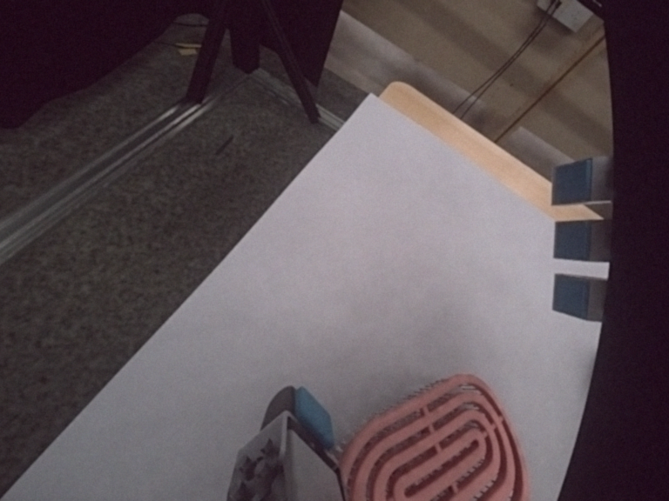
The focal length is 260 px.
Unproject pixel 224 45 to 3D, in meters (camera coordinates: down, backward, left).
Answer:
(-0.954, -1.260, 0.499)

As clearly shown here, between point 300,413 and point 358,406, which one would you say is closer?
point 300,413

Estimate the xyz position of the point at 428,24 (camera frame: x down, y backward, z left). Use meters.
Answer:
(-0.957, -1.070, -0.406)

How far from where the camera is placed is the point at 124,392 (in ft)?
0.48

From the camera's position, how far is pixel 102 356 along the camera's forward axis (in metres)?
0.71

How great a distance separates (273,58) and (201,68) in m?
0.48

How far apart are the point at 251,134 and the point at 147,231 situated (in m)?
0.54

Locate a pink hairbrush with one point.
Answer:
[487,444]

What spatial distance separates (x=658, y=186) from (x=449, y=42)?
1473 millimetres

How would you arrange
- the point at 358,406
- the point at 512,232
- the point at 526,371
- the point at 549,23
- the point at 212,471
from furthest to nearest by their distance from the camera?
the point at 549,23, the point at 512,232, the point at 526,371, the point at 358,406, the point at 212,471

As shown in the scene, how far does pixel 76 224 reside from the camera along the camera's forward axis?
81.5 cm

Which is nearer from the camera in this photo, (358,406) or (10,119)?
(358,406)

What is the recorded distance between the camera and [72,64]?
861mm

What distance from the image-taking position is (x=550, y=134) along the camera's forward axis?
1.16 m

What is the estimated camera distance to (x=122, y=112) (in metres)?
0.99

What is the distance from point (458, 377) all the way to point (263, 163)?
1.05 m

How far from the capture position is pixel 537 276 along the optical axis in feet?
0.82

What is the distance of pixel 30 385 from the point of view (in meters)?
0.66
